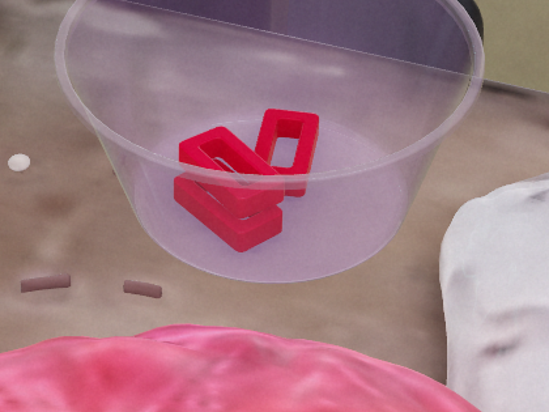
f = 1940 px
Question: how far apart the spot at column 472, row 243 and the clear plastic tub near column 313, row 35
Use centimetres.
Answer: 14.1 cm.

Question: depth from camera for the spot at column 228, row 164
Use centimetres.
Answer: 81.0 cm.

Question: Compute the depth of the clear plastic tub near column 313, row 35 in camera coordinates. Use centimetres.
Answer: 83.5 cm.

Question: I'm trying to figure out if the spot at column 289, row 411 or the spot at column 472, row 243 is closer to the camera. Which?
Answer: The spot at column 289, row 411.

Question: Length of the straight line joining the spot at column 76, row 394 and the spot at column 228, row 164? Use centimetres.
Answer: 26.6 cm.

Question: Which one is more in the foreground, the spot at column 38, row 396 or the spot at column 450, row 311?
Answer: The spot at column 38, row 396.

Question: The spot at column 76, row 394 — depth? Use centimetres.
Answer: 55.7 cm.

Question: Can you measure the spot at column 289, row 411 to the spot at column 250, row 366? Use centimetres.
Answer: 3.8 cm.

